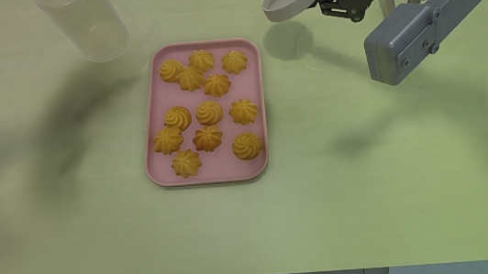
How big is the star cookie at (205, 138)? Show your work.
True span ≈ 3.8 cm
Edges: (193, 138), (221, 138)
Span in pixels = 221 − 193 = 28 px
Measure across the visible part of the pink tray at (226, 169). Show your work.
True span ≈ 17.3 cm
Edges: (147, 117), (264, 107)
Span in pixels = √((264 − 147)² + (117 − 107)²) = 117 px
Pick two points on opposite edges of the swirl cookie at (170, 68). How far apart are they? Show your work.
True span ≈ 3.7 cm
Edges: (164, 81), (175, 60)
Span in pixels = √((175 − 164)² + (81 − 60)²) = 24 px
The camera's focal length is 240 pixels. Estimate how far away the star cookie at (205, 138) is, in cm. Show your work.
Distance from the camera = focal length × true span / span in pixels = 240 × 3.8 / 28 = 32.6 cm
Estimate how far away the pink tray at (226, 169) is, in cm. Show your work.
Distance from the camera = focal length × true span / span in pixels = 240 × 17.3 / 117 = 35.5 cm
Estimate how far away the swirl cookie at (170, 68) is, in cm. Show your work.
Distance from the camera = focal length × true span / span in pixels = 240 × 3.7 / 24 = 37.0 cm
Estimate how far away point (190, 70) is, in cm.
36.5
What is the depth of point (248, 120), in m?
0.349
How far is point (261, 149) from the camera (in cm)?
34.1
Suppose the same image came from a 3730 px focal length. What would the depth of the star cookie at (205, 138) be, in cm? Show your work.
Distance from the camera = focal length × true span / span in pixels = 3730 × 3.8 / 28 = 506.2 cm
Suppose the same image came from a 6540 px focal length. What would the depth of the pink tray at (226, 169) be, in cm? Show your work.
Distance from the camera = focal length × true span / span in pixels = 6540 × 17.3 / 117 = 967.0 cm
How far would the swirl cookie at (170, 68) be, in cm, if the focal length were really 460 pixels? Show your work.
Distance from the camera = focal length × true span / span in pixels = 460 × 3.7 / 24 = 70.9 cm
